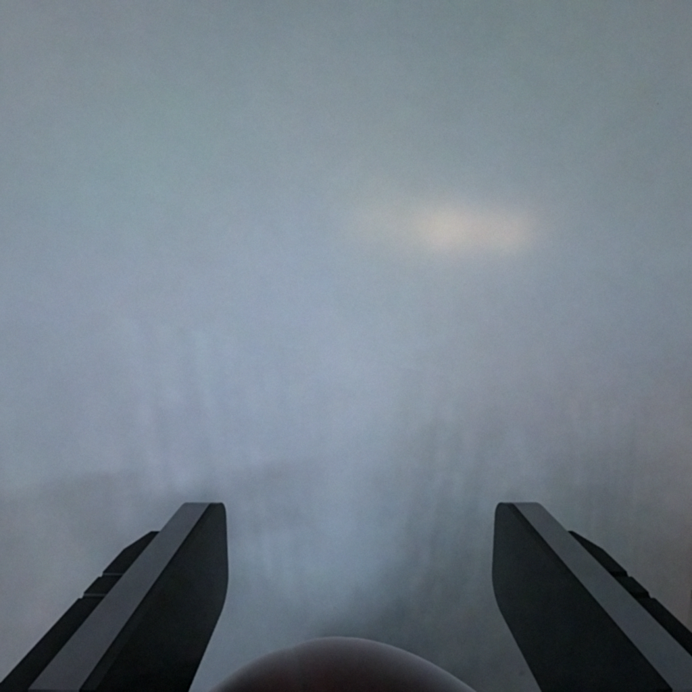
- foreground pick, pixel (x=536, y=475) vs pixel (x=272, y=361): pixel (x=272, y=361)
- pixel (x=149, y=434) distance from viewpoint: 101 mm
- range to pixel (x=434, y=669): 64 mm
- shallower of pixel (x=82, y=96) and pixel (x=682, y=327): pixel (x=82, y=96)
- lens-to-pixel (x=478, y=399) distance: 131 mm
